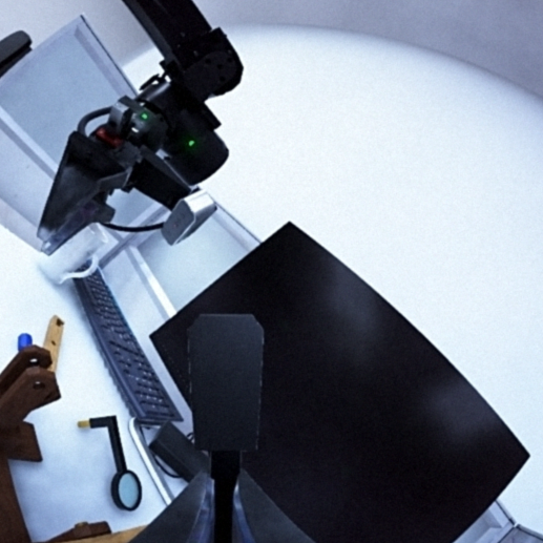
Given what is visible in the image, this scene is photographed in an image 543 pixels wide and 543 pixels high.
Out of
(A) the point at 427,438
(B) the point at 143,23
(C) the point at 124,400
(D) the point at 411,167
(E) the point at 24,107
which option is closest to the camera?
(B) the point at 143,23

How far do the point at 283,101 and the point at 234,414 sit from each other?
4.564ft

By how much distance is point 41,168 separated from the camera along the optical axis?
0.58 m

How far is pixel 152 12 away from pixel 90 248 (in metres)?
0.39

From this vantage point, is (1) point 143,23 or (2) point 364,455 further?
(2) point 364,455

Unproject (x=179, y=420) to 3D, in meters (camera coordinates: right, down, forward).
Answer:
(-0.155, 0.258, 0.466)

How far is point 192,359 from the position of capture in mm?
73

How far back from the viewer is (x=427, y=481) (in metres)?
0.28

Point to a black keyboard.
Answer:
(113, 338)

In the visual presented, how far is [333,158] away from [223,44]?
29.79 inches

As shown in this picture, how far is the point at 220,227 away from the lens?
0.83m

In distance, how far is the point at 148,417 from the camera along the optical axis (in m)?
0.38

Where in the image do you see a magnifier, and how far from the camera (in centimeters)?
[123,483], 23.5 centimeters

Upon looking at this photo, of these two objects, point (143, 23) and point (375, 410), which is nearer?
point (143, 23)

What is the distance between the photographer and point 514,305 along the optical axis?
58.3 centimetres

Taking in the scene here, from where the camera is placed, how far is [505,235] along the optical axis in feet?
2.20

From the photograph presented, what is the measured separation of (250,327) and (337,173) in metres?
0.92

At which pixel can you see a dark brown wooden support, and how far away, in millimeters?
(16, 391), 131 millimeters

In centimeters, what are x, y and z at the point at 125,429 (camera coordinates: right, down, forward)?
(-19.8, 21.8, 34.8)

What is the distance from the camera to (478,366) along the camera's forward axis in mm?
547
